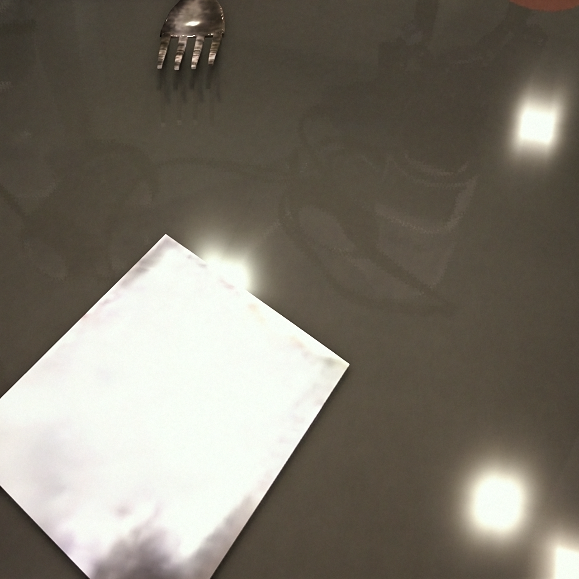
How far does the camera sit from the white paper at (110,405)? Give it in centimeters. Round it. Leave out the unit. 21
How far does the camera sit from the metal utensil at (195,20)? Give it in centimeters. Round it. Leave out the unit. 35
How far does the camera sit from the point at (62,478)? Give it in centimeters. Round it. Leave out the unit. 20
How far does the camera sit from the point at (188,499)? Give it in centimeters. Round it. Leave out the unit. 19
How far does the camera sit from the point at (62,459)? Give it in centimeters. Round it. Leave out the unit. 20
How far does the camera sit from the point at (92,427)? Give it in centimeters. Round it. Leave out the unit. 21
What's the z-distance of the point at (153,549) from the camera? Give it in centimeters. Round it. Leave out the unit. 18
